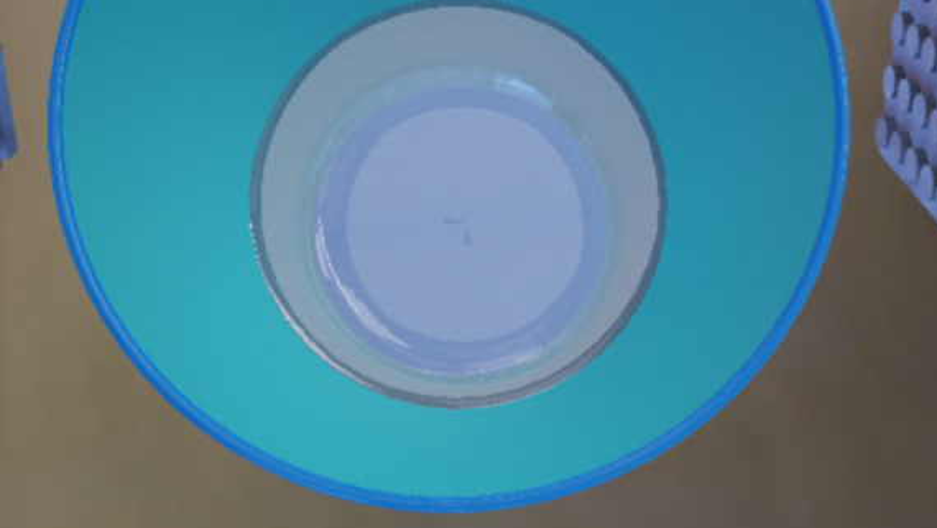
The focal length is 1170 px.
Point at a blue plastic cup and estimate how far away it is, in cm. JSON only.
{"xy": [507, 188], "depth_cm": 16.6}
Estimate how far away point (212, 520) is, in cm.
18.5
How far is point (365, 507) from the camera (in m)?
0.19
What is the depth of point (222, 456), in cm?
18.6
